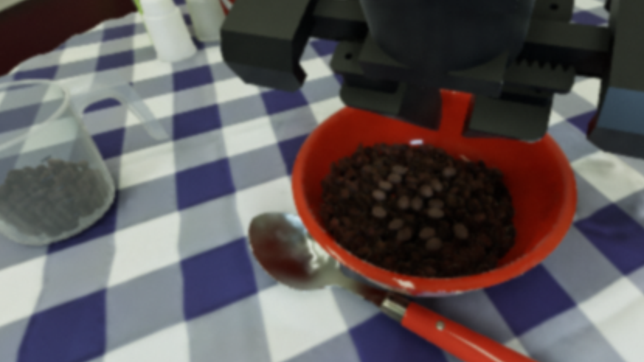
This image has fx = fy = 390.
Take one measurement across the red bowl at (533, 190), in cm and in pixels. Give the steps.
True size ≈ 15.4 cm
Opposite edges: (299, 218), (572, 169)
Size in the image = √((572 - 299)² + (218 - 169)²) = 277 px
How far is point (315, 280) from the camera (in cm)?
23.4
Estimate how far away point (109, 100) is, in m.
0.40
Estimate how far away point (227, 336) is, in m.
0.21
